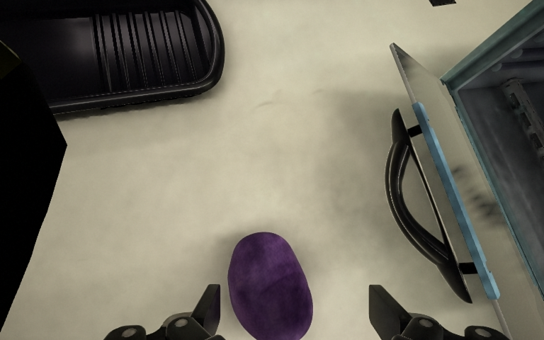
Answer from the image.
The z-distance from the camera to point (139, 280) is 0.224 m.
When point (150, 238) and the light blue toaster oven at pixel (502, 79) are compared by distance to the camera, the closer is point (150, 238).
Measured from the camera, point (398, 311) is 0.120 m away.
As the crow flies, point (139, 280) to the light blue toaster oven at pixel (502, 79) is 0.443 m.
